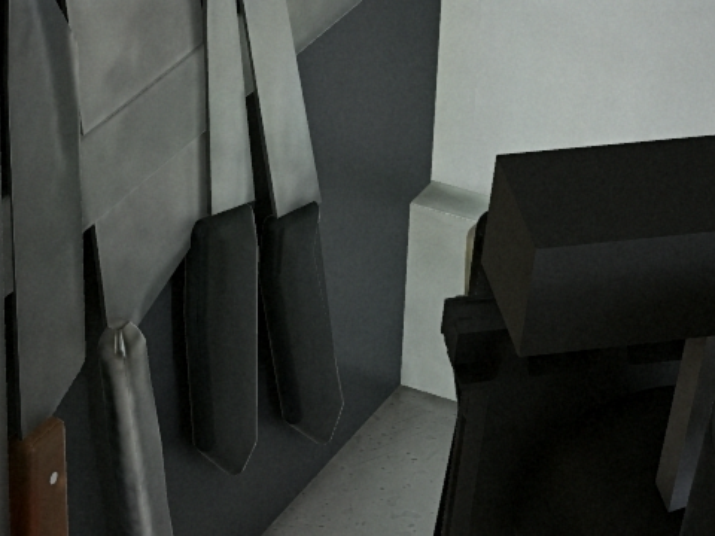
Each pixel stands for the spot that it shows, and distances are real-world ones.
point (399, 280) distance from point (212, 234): 245 millimetres.
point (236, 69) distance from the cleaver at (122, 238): 85 millimetres.
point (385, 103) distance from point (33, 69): 330 millimetres.
